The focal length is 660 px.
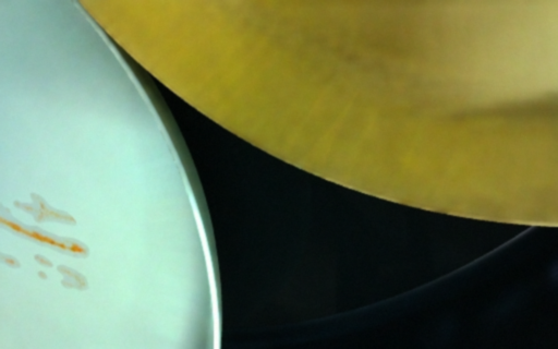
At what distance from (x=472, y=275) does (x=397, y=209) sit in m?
0.022

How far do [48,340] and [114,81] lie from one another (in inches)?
3.04

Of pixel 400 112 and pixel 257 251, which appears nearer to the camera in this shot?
pixel 400 112

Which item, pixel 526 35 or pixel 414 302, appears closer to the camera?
pixel 526 35

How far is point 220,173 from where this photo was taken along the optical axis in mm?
155

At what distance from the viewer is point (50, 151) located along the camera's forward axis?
0.158m

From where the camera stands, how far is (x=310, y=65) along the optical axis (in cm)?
12.2

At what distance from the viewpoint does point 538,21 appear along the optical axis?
0.102m

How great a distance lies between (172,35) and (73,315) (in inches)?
3.44

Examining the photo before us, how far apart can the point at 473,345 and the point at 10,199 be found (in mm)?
116

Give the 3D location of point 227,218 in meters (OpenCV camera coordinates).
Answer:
(-0.013, 0.011, 0.161)

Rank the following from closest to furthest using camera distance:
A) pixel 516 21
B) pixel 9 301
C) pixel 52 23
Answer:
pixel 516 21
pixel 52 23
pixel 9 301

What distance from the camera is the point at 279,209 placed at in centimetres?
15.4

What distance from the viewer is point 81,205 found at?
160 millimetres

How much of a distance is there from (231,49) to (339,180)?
34mm

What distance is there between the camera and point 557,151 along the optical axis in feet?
0.335

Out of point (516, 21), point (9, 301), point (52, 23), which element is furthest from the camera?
point (9, 301)

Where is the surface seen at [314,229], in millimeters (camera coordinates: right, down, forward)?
(8, 13, 153)

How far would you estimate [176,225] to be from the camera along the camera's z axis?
15.3 centimetres

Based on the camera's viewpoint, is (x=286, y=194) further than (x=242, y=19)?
Yes

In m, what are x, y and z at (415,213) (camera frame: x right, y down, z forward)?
(0.030, 0.008, 0.142)

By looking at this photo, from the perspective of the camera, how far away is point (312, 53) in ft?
0.401

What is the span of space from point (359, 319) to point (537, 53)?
3.20 inches
